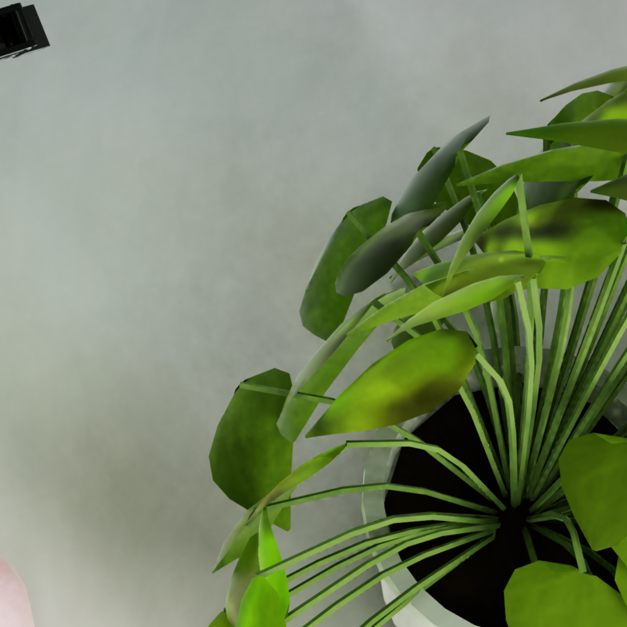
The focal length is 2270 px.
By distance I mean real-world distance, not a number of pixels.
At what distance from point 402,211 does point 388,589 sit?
0.18 metres

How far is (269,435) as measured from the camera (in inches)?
41.04

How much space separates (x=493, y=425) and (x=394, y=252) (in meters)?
0.12

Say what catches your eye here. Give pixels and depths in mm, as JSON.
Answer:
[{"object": "green potted plant", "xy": [544, 438], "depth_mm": 1013}]

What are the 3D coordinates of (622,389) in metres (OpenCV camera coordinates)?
(0.142, 0.035, 1.041)

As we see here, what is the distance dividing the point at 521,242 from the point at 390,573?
0.15 metres

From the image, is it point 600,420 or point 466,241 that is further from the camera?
point 600,420

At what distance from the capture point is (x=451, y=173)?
3.691 ft

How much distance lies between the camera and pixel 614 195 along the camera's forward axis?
883 millimetres

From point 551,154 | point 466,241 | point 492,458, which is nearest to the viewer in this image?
point 466,241

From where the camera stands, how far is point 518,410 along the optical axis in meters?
1.05

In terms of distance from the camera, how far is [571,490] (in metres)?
0.92

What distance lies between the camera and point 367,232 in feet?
3.31

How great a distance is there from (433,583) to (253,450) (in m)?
0.11

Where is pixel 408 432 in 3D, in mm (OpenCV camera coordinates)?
(41, 52, 988)

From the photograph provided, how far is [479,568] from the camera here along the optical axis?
1.02 metres

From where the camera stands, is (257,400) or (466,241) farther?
(257,400)

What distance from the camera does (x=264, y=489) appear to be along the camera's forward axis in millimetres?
1056
